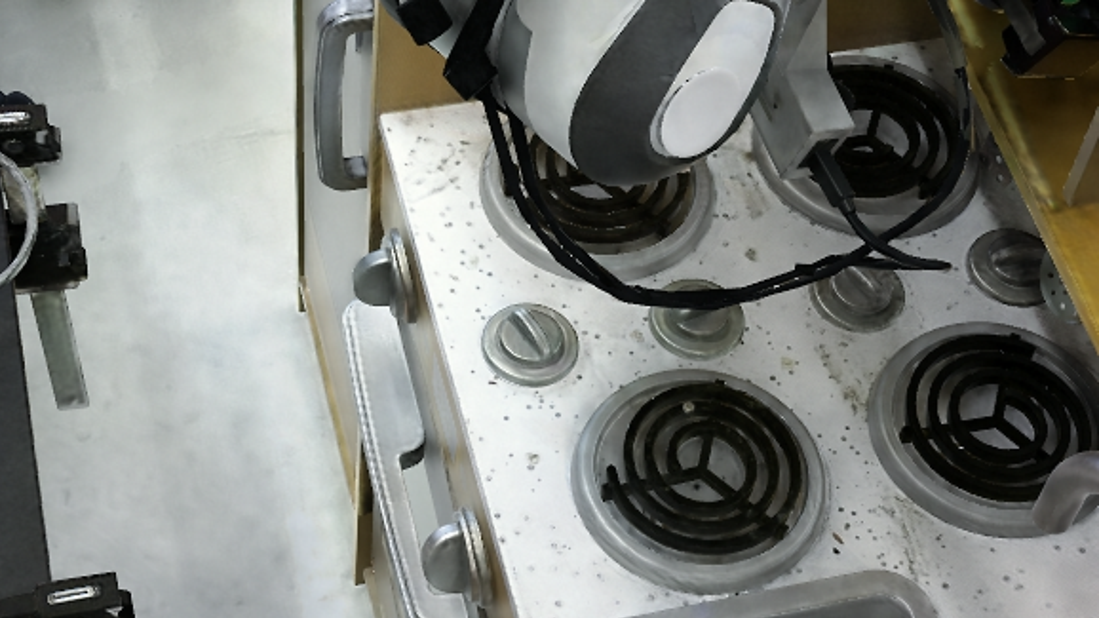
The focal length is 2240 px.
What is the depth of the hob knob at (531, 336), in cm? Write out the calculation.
True span ≈ 3.5 cm
Edge pixels: (498, 336), (562, 336)
Apparent span = 562 - 498 = 64 px
Distance = focal length * true span / apparent span = 2240 * 3.5 / 64 = 122.5 cm
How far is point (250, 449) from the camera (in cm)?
184.4
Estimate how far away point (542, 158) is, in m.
1.296
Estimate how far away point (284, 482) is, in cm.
182.9
